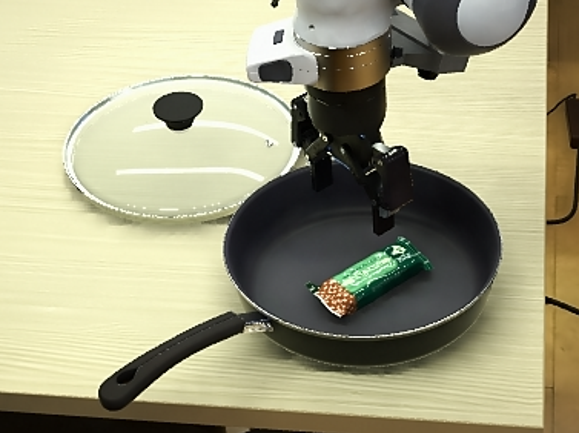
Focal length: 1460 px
What depth would a depth sensor at the camera report for the glass lid seen at <160, 172>?
Somewhere near 5.3 ft.
What depth would a depth sensor at the camera report for the green snack packet seen at <343, 289>?
Somewhere near 4.8 ft.
What depth would a depth sensor at the camera report for the spot at <555, 166>?
Somewhere near 9.2 ft.
